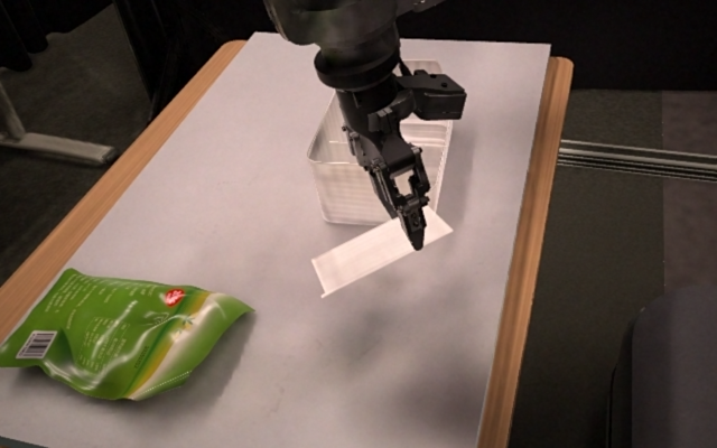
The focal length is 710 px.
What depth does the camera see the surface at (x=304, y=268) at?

Approx. 77.1cm

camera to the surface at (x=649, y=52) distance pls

Approx. 205.5cm

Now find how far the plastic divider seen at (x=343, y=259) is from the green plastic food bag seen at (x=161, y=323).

Approx. 18.8cm

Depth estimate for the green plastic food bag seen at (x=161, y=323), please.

Approx. 69.1cm

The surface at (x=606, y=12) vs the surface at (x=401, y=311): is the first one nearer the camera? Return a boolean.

False

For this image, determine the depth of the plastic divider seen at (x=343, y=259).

Approx. 68.3cm

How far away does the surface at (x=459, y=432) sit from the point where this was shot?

Approx. 60.0cm

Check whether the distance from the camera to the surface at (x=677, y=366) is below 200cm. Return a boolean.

True

